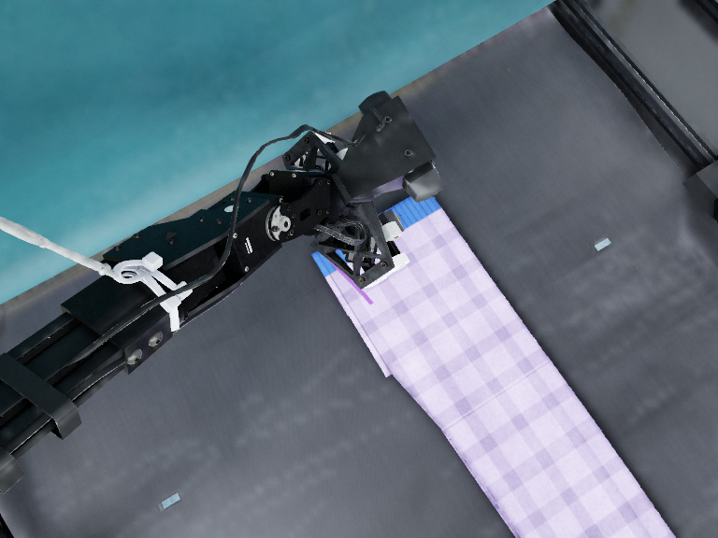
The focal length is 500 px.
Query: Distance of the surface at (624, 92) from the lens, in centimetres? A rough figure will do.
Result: 63 centimeters
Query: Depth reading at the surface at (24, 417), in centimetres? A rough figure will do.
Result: 23 centimeters
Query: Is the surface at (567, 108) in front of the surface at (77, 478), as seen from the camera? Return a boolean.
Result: false
